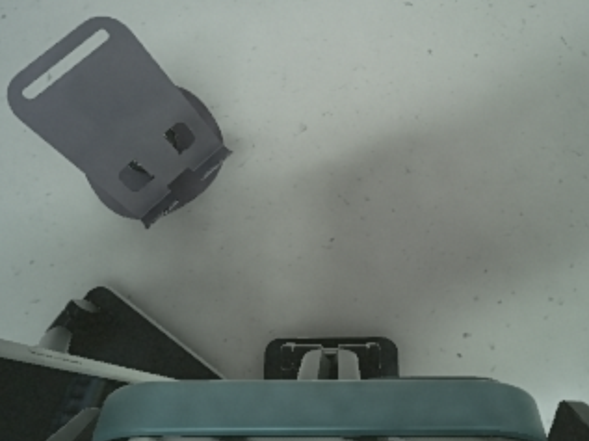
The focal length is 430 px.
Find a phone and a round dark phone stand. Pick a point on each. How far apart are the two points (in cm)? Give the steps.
Phone: pixel (309, 438), depth ~ 6.1 cm
Round dark phone stand: pixel (145, 146), depth ~ 20.9 cm
Gap in the image plane ~ 11.2 cm
Depth gap = 20.9 - 6.1 = 14.8 cm
Straight-line distance = sqrt(gap in the image plane**2 + depth gap**2) = sqrt(11.2**2 + 14.8**2) = 18.6 cm
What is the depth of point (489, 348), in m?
0.23
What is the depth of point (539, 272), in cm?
24.3
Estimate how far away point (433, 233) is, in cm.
24.9
